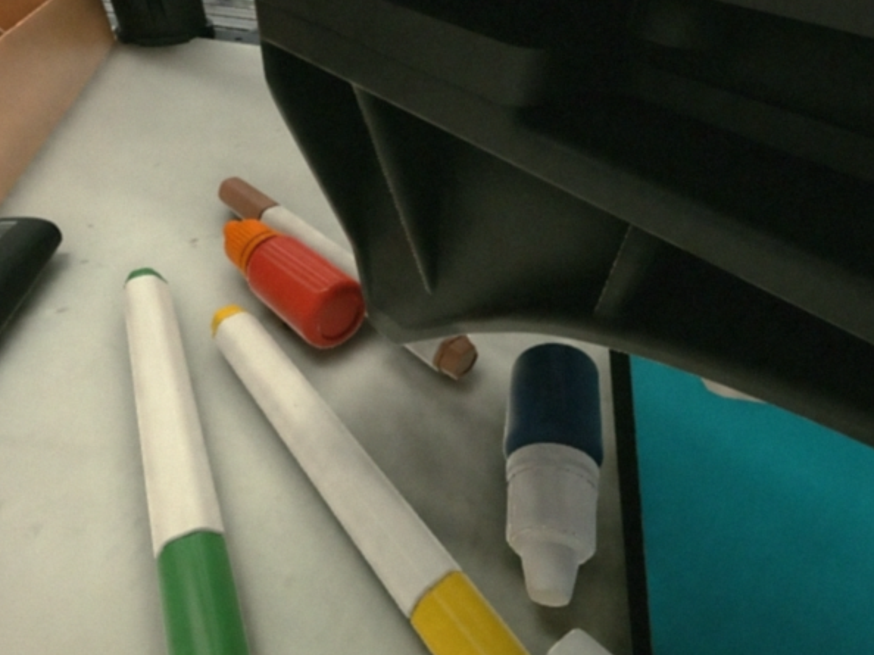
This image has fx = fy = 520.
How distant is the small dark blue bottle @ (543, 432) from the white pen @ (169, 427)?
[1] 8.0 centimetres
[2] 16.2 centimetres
[1]

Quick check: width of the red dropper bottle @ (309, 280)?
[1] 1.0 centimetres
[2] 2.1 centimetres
[2]

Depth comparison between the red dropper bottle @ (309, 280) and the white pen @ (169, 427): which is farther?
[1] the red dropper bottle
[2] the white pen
[1]

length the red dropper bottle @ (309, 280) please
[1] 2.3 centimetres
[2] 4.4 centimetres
[2]

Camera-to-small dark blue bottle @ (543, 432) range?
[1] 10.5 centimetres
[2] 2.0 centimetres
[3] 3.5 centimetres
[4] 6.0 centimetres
[1]

